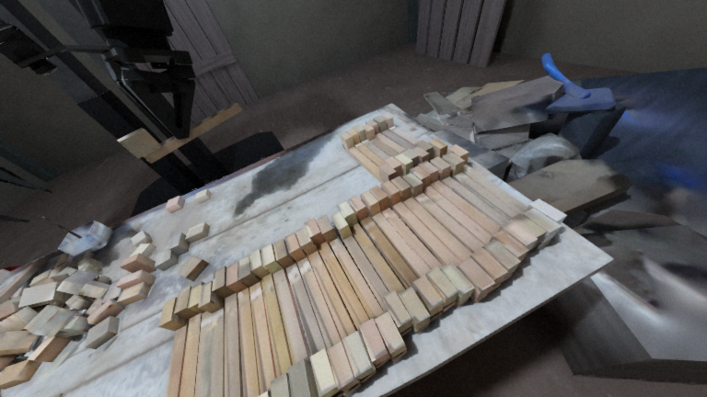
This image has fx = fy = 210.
Query: Tell me how far into the scene the wooden block at column 39, row 299 sits, measured from the camera. Round it.
Result: 30 cm
Query: Tell me how far into the scene the grey bag at column 531, row 159 sits, measured from the camera. Round it.
Result: 56 cm
Query: Tell me how far into the scene the spot at pixel column 292, row 303 sits, measured from the camera. Round it.
Result: 25 cm
Query: Tell me how far into the scene the spot at pixel column 63, row 49 sits, measured from the camera. Round it.
Result: 20 cm
Query: Tell me how far into the scene the spot at pixel column 141, row 207 sits, measured from the camera. Round it.
Result: 80 cm
Query: Tell me how far into the scene the spot at pixel column 515, row 162 sits, measured from the camera. Round it.
Result: 60 cm
Query: Tell me how far into the scene the spot at pixel column 255, row 154 sits, measured from the camera. Round it.
Result: 87 cm
